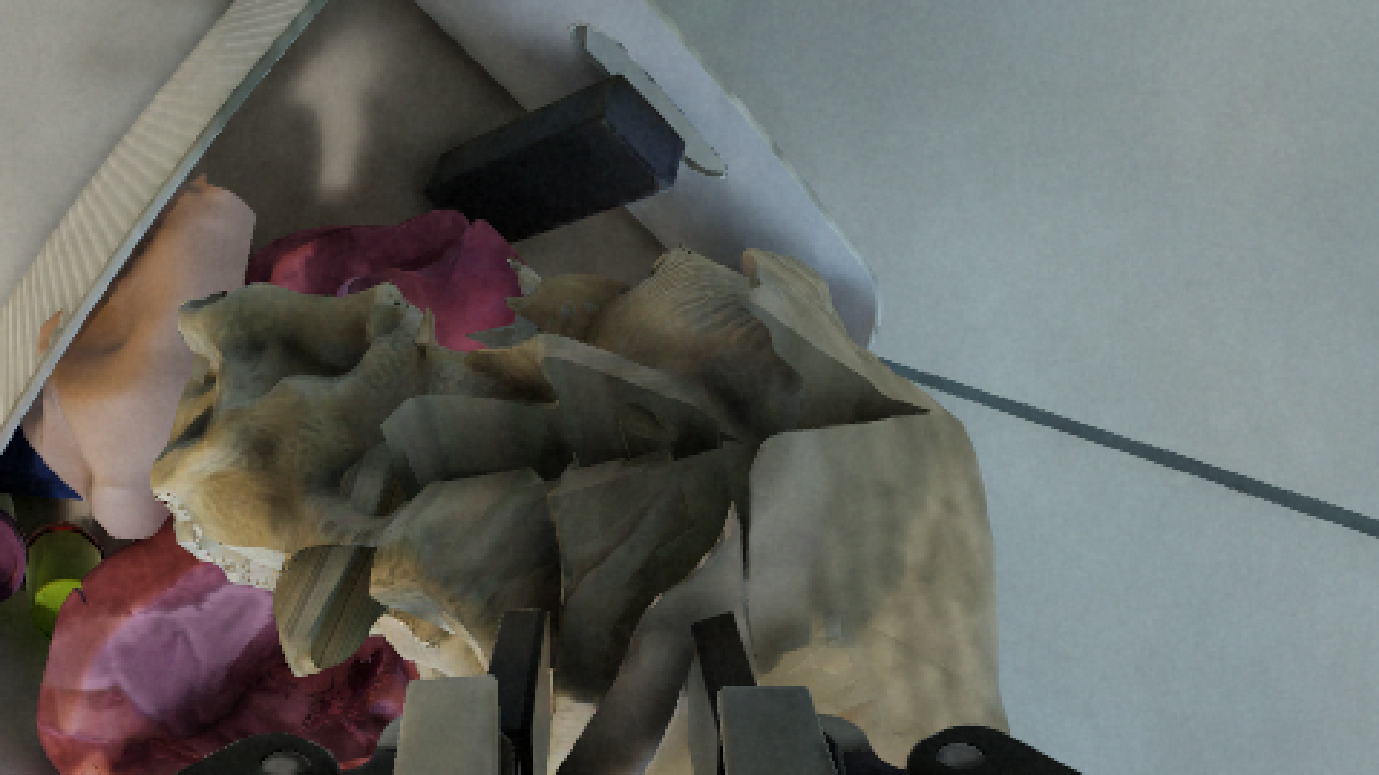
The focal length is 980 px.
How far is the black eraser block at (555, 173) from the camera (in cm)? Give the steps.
True span ≈ 5.5 cm
Endpoints: (530, 112), (576, 221)
Span in the image = sqrt((576 - 530)^2 + (221 - 112)^2) = 118 px
Distance = focal length * true span / span in the image = 980 * 5.5 / 118 = 45.7 cm
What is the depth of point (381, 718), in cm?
35.2
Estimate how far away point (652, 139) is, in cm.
41.5
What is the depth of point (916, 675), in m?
0.15
